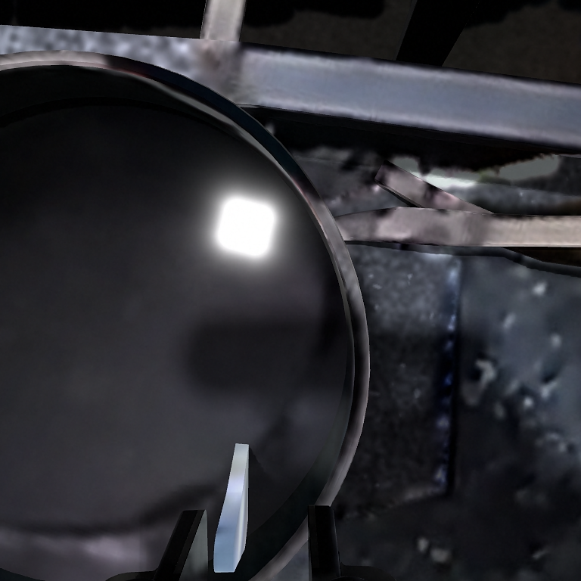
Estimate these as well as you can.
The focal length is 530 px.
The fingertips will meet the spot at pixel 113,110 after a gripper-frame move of 5.9 centimetres to the left, 13.9 centimetres up and 5.7 centimetres forward.
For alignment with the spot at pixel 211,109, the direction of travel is left.
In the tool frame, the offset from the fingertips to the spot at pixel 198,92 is 2.0 centimetres to the left, 13.3 centimetres up and 2.0 centimetres forward.
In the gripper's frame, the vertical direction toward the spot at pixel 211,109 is up.
